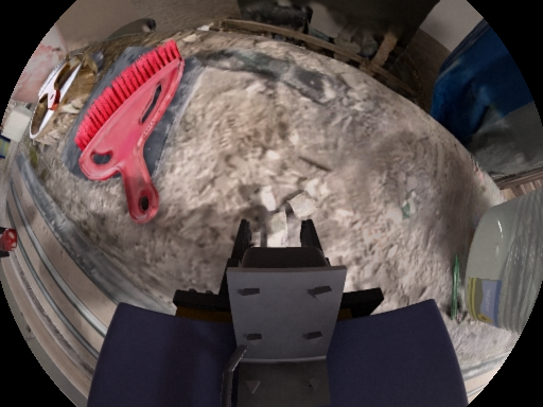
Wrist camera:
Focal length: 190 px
**Question:** Is the separation between the pink plastic hand brush at pixel (125, 98) and the tool tip below 400 millimetres?
**Answer:** Yes

**Question:** Is the separation between the spot at (352, 133) and the tool tip below 47 millimetres?
**Answer:** No

**Question:** Is the separation between the spot at (340, 126) and the tool tip below 230 millimetres?
**Answer:** Yes

**Question:** Is the separation between the spot at (361, 186) and the tool tip below 50 millimetres?
**Answer:** No

